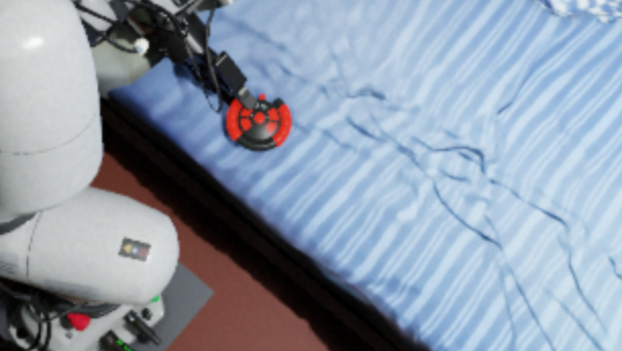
Can you tell how far point (543, 23) is from the camera?
[A] 39.2 cm
[B] 122.9 cm
[C] 217.5 cm
[D] 69.4 cm
Answer: B
Work out which of point (245, 145) and point (274, 296) is closer to the camera.
[A] point (274, 296)
[B] point (245, 145)
Answer: B
Given 80 cm, is point (468, 264) nearer the camera than that?
[A] No
[B] Yes
Answer: A
What distance separates point (521, 196) from the camera?
[A] 114.6 cm
[B] 76.4 cm
Answer: A
the depth at point (555, 94)?
[A] 185.2 cm
[B] 119.8 cm
Answer: B
Range to point (472, 247)?
[A] 112.9 cm
[B] 159.5 cm
Answer: A
